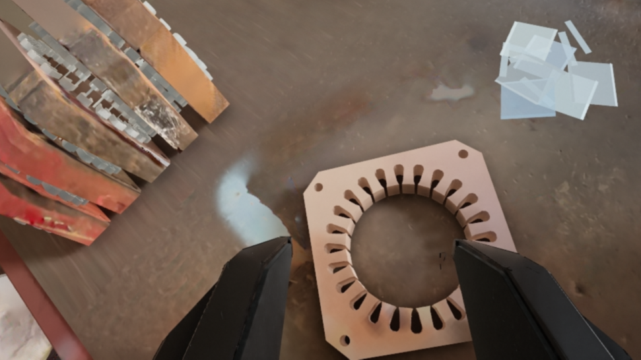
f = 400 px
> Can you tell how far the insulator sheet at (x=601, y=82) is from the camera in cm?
It's 29 centimeters away.
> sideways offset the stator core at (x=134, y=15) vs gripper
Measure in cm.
Roughly 14 centimeters left for the stator core at (x=134, y=15).
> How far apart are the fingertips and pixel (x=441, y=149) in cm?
About 20 centimeters straight-line.
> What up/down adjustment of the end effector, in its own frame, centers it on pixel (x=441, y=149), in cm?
In the end effector's frame, the vertical correction needed to align with pixel (x=441, y=149) is 4 centimeters down.
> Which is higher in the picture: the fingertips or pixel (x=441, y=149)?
Pixel (x=441, y=149) is higher in the picture.
